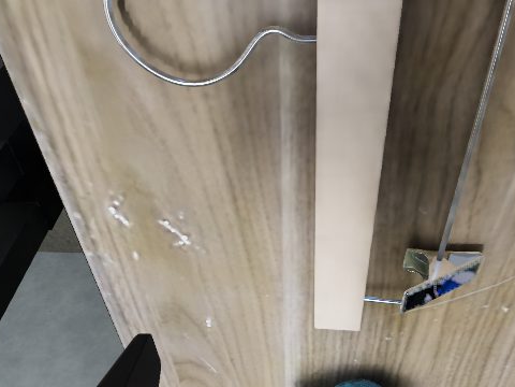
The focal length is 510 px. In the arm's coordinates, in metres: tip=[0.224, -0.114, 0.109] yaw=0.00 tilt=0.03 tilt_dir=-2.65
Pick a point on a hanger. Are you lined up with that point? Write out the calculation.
Hanger: at (346, 47)
Spot straight below the gripper: (339, 111)
Gap right in the image ≈ 0.001 m
Gap up in the image ≈ 0.026 m
Image right, in the arm's axes = (cos(yaw), sin(yaw)) = (cos(0.00), sin(0.00)) = (1.000, 0.000)
Image up, in the arm's axes = (-sin(yaw), cos(yaw)) = (0.000, 1.000)
Move = gap right · image right + gap up · image up = 0.001 · (1.000, 0.000) + 0.026 · (0.000, 1.000) = (0.001, 0.026) m
Goal = tip + move = (0.224, -0.114) + (0.001, 0.026) = (0.225, -0.088) m
Distance to move = √(0.001² + 0.026²) = 0.026 m
Lined up (within 0.02 m)? 0.026 ≥ 0.02, so no
